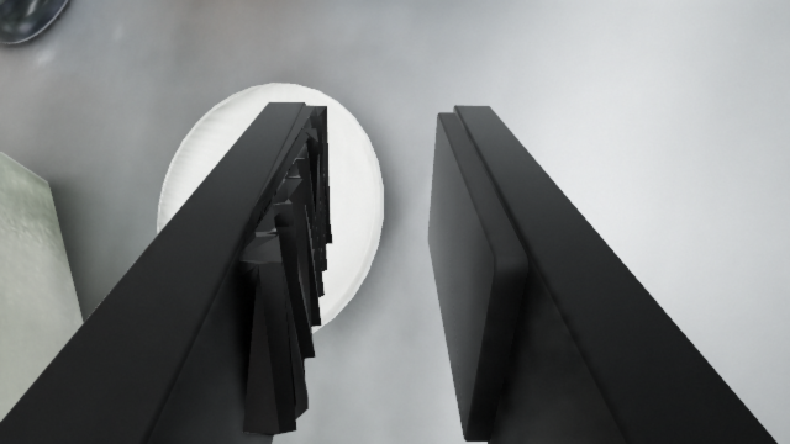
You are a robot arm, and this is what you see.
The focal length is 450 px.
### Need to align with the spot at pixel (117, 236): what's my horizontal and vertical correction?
0.108 metres left / 0.062 metres down

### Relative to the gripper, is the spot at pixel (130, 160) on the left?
yes

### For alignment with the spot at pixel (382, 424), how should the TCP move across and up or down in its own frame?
0.001 metres left / 0.086 metres down

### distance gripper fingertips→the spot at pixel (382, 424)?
0.086 metres

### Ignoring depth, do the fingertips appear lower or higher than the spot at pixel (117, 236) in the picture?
higher

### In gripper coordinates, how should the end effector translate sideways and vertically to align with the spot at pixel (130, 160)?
0.104 metres left / 0.037 metres down

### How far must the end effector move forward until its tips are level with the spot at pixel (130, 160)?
0.100 metres

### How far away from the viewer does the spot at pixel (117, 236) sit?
0.185 metres

